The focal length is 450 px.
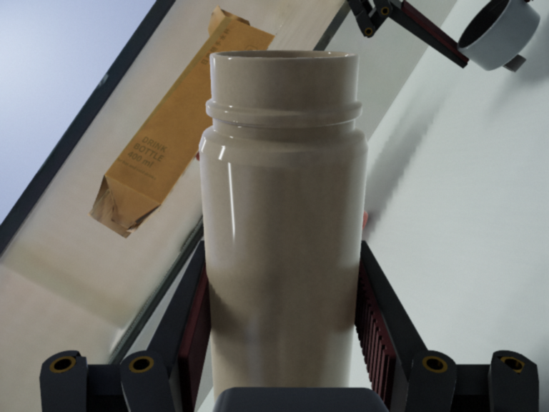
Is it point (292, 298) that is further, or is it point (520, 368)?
point (292, 298)

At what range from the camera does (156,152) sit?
429mm

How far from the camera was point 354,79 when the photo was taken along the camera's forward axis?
13.6 centimetres

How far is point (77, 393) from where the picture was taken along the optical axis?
10.4cm

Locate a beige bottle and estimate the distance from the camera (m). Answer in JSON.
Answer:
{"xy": [282, 111], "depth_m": 0.126}

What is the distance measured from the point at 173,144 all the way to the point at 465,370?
1.184 feet

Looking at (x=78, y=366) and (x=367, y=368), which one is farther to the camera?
(x=367, y=368)

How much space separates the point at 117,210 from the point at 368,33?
0.272 m

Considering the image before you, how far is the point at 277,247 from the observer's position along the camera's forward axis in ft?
0.450

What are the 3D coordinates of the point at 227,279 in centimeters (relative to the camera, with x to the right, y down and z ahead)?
(-1.5, 2.4, 14.9)

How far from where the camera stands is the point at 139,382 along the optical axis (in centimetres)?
10.7

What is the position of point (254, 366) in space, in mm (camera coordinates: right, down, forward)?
(-7, 55, 156)

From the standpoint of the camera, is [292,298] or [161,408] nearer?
[161,408]

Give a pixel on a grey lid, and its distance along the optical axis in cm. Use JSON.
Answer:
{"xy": [498, 43], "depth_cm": 33.2}

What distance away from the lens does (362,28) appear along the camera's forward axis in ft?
1.190

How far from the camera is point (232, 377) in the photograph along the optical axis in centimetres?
16.3

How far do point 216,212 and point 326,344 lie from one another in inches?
2.33

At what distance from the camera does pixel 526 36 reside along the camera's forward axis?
1.075 ft
